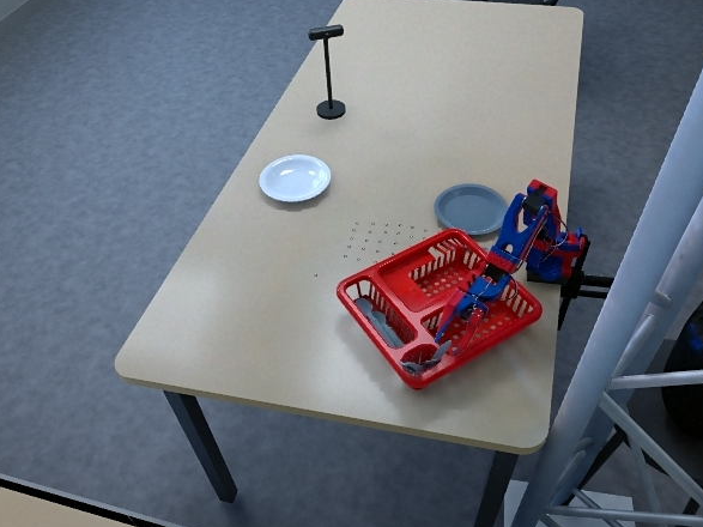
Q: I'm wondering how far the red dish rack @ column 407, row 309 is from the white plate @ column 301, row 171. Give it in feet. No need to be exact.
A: ~2 feet
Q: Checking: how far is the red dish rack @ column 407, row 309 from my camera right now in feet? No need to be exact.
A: ~4 feet
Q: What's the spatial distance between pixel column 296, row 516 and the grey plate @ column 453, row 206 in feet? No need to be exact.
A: ~3 feet
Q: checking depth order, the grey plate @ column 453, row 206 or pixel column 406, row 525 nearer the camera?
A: The grey plate @ column 453, row 206
